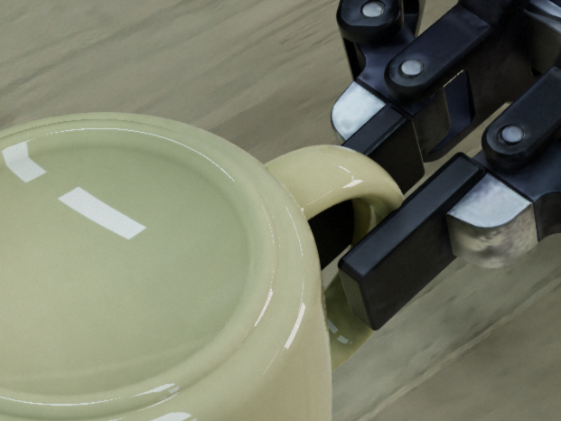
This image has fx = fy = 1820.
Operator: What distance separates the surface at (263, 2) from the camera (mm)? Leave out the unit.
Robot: 541
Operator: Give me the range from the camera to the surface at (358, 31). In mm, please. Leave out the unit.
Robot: 398
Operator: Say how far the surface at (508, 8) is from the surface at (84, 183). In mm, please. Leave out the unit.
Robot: 107
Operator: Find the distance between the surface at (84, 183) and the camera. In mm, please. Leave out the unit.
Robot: 334
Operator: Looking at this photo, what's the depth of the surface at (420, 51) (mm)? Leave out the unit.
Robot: 390
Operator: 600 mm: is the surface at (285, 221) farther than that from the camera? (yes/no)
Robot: no
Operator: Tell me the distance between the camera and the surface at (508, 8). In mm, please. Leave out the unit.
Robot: 389
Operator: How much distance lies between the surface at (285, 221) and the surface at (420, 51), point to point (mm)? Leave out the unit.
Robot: 80
